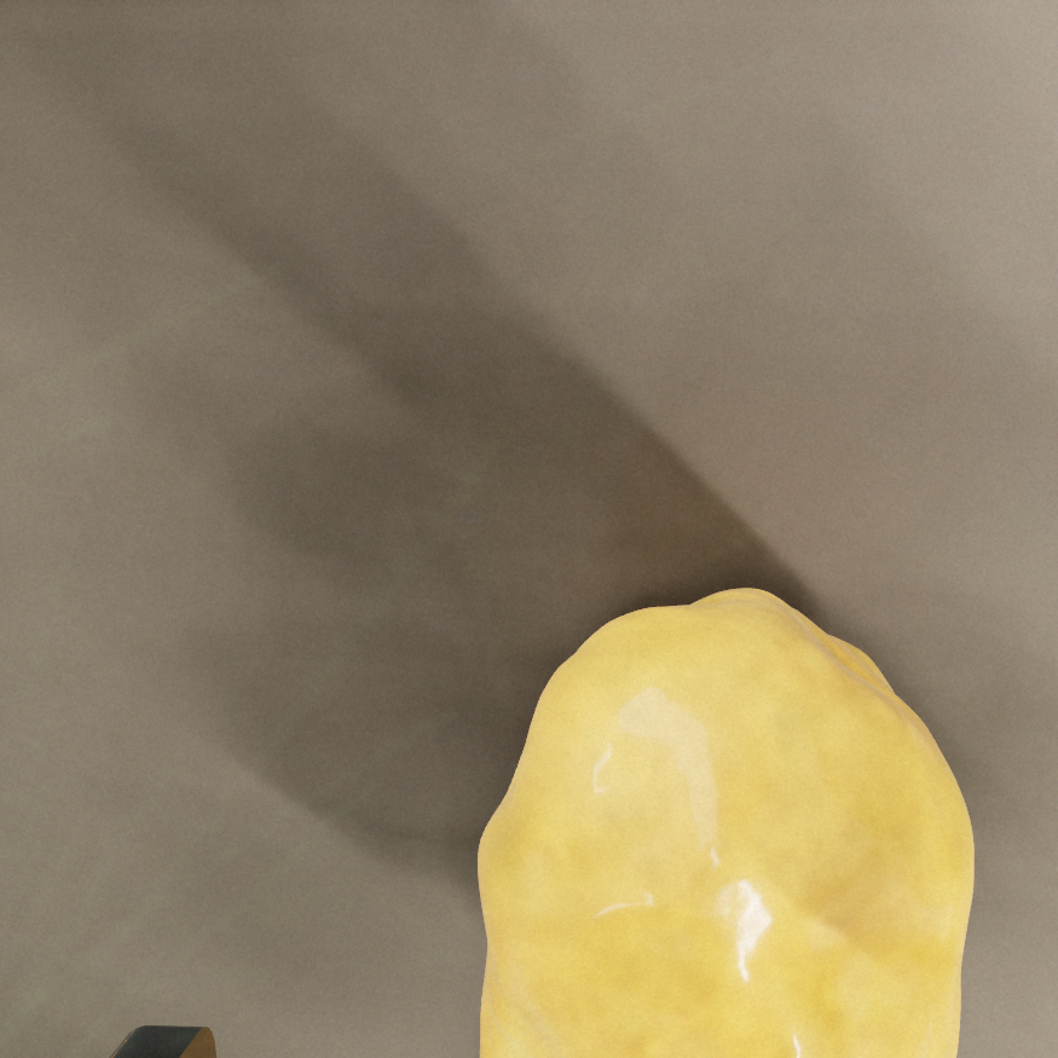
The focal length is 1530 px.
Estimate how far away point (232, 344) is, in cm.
18.3
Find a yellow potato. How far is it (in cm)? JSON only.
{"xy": [735, 874], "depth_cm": 15.5}
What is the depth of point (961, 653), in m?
0.212
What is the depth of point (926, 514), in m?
0.198
